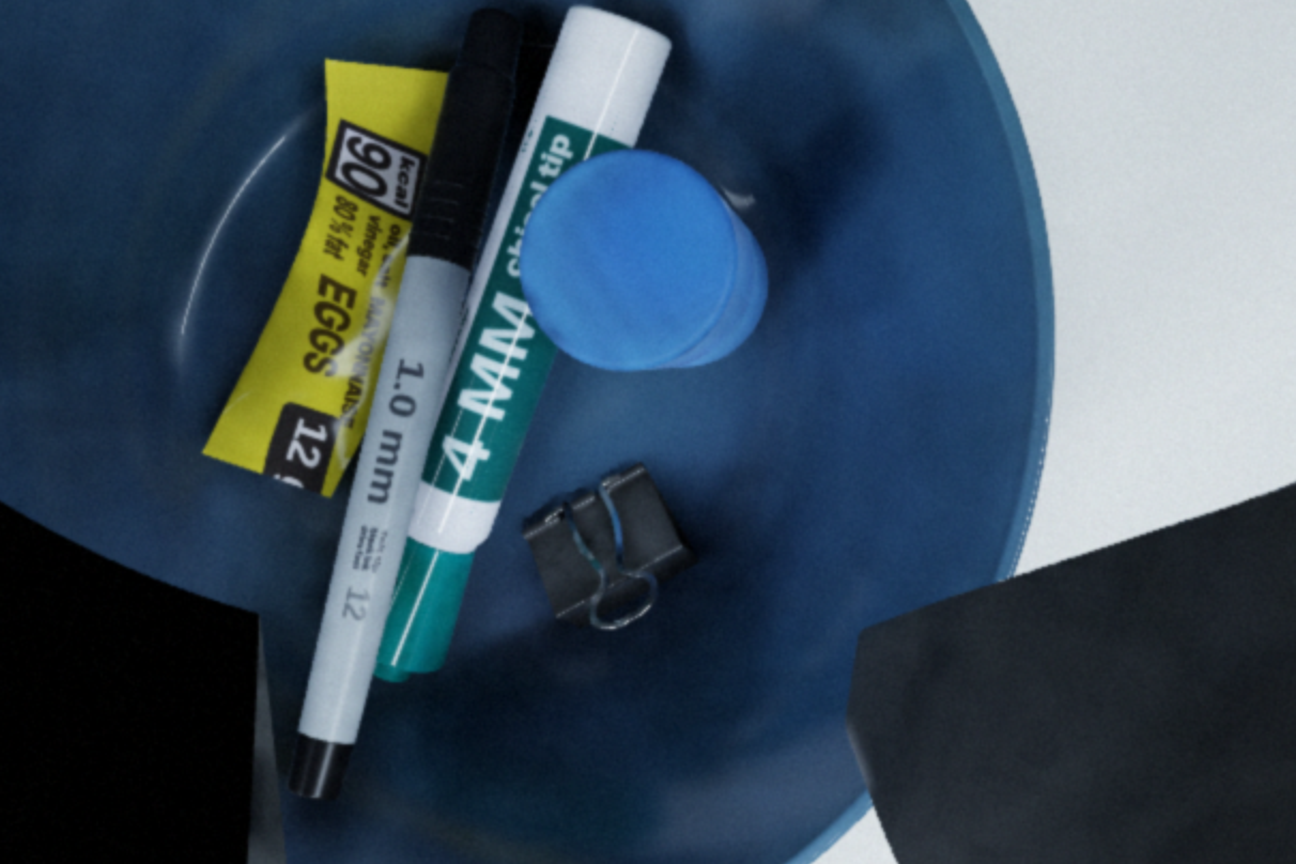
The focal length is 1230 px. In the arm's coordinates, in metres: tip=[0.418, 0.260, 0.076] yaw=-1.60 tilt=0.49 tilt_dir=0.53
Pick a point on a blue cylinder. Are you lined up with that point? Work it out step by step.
Blue cylinder: pixel (608, 268)
Spot straight below the gripper: (643, 530)
Offset right in the picture ≈ 0.004 m
Offset up in the picture ≈ 0.041 m
Picture right, in the arm's axes = (cos(yaw), sin(yaw)) = (cos(-1.60), sin(-1.60)) = (-0.029, -1.000)
Picture up, in the arm's axes = (-sin(yaw), cos(yaw)) = (1.000, -0.029)
Move = offset right × picture right + offset up × picture up = 0.004 × (-0.029, -1.000) + 0.041 × (1.000, -0.029) = (0.041, -0.005) m
Goal = tip + move = (0.418, 0.260) + (0.041, -0.005) = (0.459, 0.255) m
Length of the move = √(0.041² + (-0.005)²) = 0.041 m
Lined up (within 0.02 m)? 0.041 ≥ 0.02, so no
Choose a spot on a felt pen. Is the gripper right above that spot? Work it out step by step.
Felt pen: pixel (341, 644)
Spot straight below the gripper: (643, 530)
Offset right in the picture ≈ -0.044 m
Offset up in the picture ≈ -0.016 m
Picture right, in the arm's axes = (cos(yaw), sin(yaw)) = (cos(-1.60), sin(-1.60)) = (-0.029, -1.000)
Picture up, in the arm's axes = (-sin(yaw), cos(yaw)) = (1.000, -0.029)
Move = offset right × picture right + offset up × picture up = -0.044 × (-0.029, -1.000) + (-0.016) × (1.000, -0.029) = (-0.015, 0.044) m
Goal = tip + move = (0.418, 0.260) + (-0.015, 0.044) = (0.403, 0.304) m
Length of the move = √((-0.015)² + 0.044²) = 0.046 m
Lined up (within 0.02 m)? 0.046 ≥ 0.02, so no
